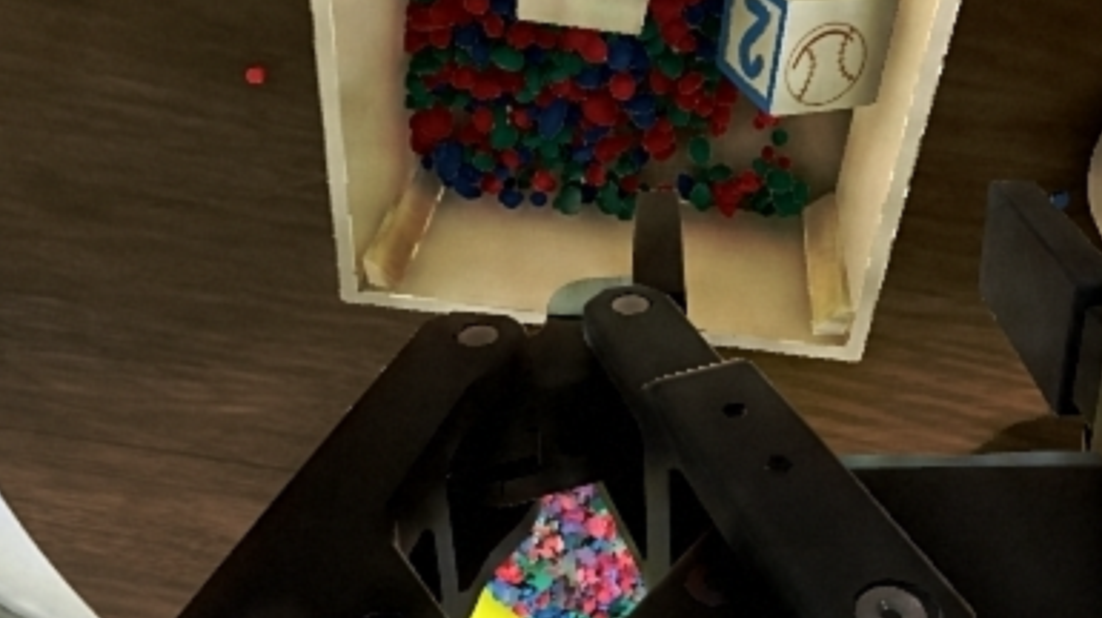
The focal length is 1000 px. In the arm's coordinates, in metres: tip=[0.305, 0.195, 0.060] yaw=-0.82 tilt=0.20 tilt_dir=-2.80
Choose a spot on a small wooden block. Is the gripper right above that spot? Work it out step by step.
Small wooden block: pixel (802, 4)
Going straight down, the gripper lands at: (806, 60)
Error right in the picture ≈ -0.001 m
Error up in the picture ≈ 0.015 m
Picture right, in the arm's axes = (cos(yaw), sin(yaw)) = (cos(-0.82), sin(-0.82)) = (0.682, -0.731)
Picture up, in the arm's axes = (-sin(yaw), cos(yaw)) = (0.731, 0.682)
Move = error right × picture right + error up × picture up = -0.001 × (0.682, -0.731) + 0.015 × (0.731, 0.682) = (0.010, 0.011) m
Target = tip + move = (0.305, 0.195) + (0.010, 0.011) = (0.315, 0.206) m
Length of the move = √(0.010² + 0.011²) = 0.015 m
Lined up (within 0.02 m)? 0.015 < 0.02, so yes
